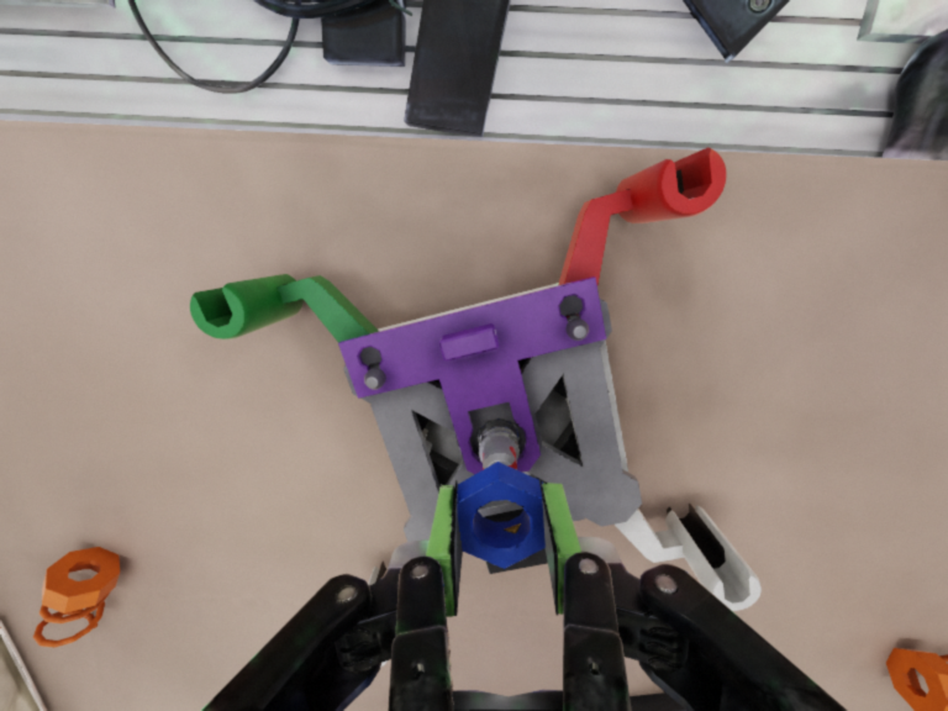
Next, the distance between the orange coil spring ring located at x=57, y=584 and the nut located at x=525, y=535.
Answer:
Around 13.0 in
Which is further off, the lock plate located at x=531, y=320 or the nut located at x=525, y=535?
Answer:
The lock plate
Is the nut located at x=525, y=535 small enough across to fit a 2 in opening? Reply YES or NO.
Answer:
YES
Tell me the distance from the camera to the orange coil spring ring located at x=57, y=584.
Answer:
Around 10.3 in
